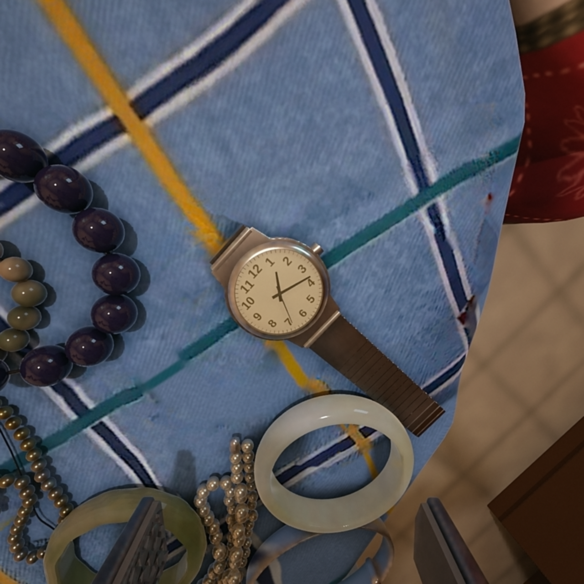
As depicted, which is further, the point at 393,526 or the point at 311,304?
the point at 393,526

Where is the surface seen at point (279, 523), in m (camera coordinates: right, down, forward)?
(-0.006, 0.119, 0.149)

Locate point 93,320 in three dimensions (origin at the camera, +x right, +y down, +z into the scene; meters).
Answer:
(-0.066, 0.009, 0.096)

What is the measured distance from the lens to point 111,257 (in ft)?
0.308

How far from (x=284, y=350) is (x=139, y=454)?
0.078 m

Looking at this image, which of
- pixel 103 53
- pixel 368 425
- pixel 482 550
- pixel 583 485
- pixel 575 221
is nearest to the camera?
pixel 103 53

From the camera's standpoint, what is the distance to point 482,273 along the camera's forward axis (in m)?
0.129

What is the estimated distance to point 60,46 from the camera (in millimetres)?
88

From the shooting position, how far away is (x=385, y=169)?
111 millimetres

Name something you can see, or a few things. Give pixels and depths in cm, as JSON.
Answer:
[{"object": "silver wristwatch", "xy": [288, 294], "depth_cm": 10.4}, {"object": "dark purple bead bracelet", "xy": [72, 189], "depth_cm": 8.5}, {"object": "pearl necklace", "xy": [237, 560], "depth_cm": 13.4}, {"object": "pale jade bangle", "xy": [402, 461], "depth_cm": 12.6}, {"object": "beige green bead bracelet", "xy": [17, 270], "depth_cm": 9.3}, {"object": "brown bead necklace", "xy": [16, 534], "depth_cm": 12.1}]

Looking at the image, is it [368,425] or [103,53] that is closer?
[103,53]

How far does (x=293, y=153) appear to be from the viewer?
0.345 ft

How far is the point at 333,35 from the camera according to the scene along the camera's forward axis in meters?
0.098

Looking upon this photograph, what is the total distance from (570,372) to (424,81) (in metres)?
1.273

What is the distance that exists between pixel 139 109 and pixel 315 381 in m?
0.122

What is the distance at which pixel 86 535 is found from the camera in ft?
0.437

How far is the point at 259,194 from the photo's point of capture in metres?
0.107

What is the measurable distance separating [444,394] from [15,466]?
0.630ft
